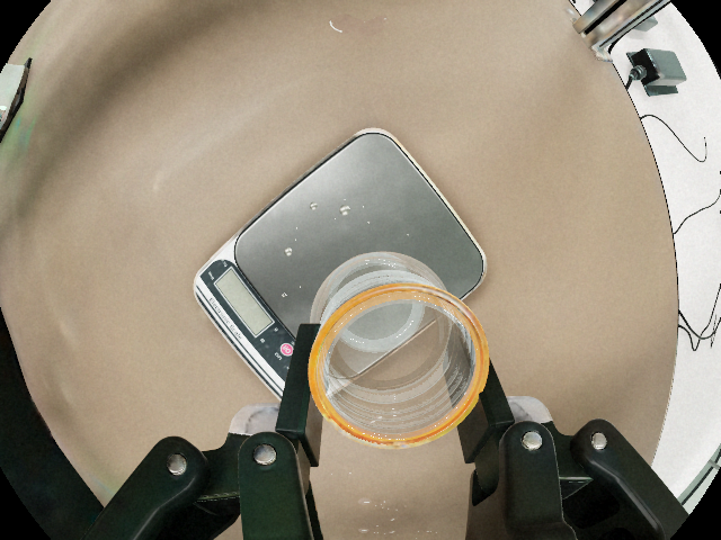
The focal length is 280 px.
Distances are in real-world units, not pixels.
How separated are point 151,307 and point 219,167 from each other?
155mm

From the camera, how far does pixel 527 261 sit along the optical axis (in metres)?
0.220

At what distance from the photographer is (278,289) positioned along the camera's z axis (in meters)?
0.192

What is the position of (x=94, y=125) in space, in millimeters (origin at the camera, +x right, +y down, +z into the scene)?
(-335, -182, 208)

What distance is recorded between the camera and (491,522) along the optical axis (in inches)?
1.38

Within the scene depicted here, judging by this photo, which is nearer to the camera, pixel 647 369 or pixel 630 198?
pixel 630 198

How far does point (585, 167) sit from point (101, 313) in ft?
1.816

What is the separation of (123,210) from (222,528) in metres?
0.306

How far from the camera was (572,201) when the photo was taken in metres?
0.214

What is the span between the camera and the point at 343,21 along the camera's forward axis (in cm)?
19.8

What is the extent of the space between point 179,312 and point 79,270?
18.1 centimetres

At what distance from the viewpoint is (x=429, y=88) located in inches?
8.11

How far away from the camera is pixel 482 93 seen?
0.673 ft

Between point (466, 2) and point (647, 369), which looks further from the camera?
point (647, 369)

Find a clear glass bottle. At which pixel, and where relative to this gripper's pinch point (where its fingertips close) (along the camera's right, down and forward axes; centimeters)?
[370, 314], offset (-0.4, 0.0, 6.4)

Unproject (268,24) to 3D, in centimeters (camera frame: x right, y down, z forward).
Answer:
(-9.3, -24.8, 19.9)

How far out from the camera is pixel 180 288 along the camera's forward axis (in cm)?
22.7
